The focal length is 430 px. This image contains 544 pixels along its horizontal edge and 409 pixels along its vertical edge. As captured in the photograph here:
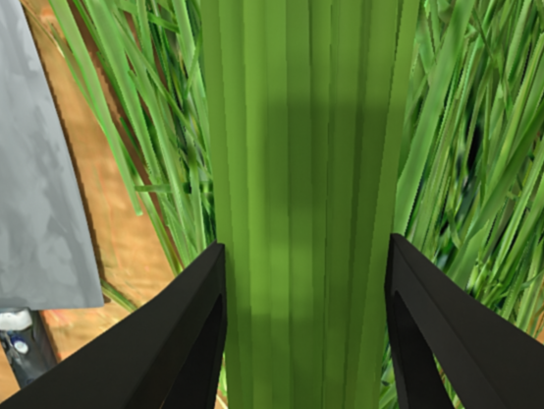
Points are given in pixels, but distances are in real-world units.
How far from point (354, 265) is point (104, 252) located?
0.180 metres

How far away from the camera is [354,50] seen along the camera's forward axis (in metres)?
0.089

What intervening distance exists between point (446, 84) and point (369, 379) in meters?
0.097

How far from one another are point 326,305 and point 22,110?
0.181m

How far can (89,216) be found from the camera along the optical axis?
238 millimetres

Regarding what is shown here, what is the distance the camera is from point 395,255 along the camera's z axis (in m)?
0.102

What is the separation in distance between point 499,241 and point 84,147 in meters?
0.195

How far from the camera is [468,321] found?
6.8 centimetres

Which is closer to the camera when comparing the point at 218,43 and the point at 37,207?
the point at 218,43

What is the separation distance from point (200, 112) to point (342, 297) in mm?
98

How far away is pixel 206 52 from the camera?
0.098 m

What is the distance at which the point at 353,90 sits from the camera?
9.1cm

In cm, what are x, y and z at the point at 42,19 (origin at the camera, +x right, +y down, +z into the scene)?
(-10.0, -8.2, 19.9)

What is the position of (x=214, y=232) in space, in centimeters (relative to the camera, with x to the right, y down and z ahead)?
(-2.7, 1.3, 20.9)

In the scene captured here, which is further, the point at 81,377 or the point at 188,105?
the point at 188,105

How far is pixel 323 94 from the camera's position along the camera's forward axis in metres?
0.092

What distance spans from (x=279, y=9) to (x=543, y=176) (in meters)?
0.124

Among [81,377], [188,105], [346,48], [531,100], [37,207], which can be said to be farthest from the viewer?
[37,207]

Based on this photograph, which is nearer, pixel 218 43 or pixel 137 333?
pixel 137 333

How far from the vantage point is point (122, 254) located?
246mm

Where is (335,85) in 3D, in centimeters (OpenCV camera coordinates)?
(1.4, -2.6, 9.4)

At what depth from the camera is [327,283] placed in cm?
10.7

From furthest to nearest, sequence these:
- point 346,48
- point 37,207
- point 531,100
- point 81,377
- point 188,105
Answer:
point 37,207, point 188,105, point 531,100, point 346,48, point 81,377
